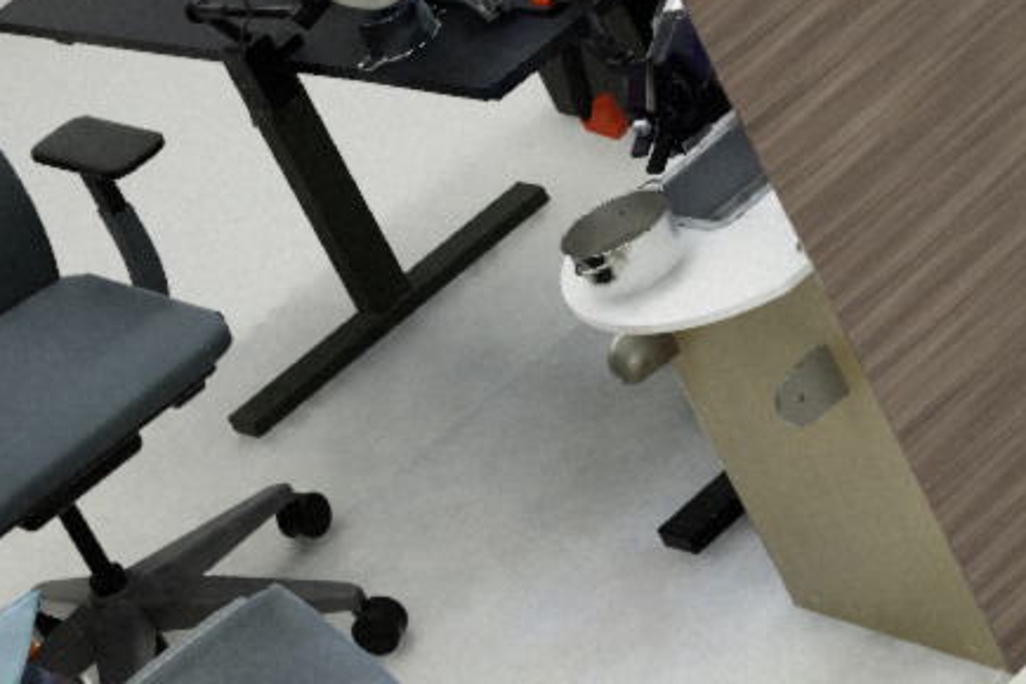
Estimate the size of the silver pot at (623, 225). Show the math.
Actual size: about 11.8 cm
Edges: (575, 267), (674, 218)
Size in pixels = sqrt((674 - 575)^2 + (267 - 218)^2) = 110 px
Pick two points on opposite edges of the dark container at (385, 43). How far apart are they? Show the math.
Actual size: about 8.8 cm
Edges: (363, 41), (431, 13)
Size in pixels = sqrt((431 - 363)^2 + (41 - 13)^2) = 74 px
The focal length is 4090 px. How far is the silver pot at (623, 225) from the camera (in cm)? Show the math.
Distance = focal length * actual size / size in pixels = 4090 * 11.8 / 110 = 438.7 cm
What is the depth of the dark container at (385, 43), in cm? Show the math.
Distance = focal length * actual size / size in pixels = 4090 * 8.8 / 74 = 486.4 cm
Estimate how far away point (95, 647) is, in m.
5.157
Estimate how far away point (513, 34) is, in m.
4.791
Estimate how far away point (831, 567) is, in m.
4.691
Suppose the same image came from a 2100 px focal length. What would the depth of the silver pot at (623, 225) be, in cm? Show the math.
Distance = focal length * actual size / size in pixels = 2100 * 11.8 / 110 = 225.3 cm
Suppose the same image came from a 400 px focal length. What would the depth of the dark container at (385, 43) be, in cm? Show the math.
Distance = focal length * actual size / size in pixels = 400 * 8.8 / 74 = 47.6 cm
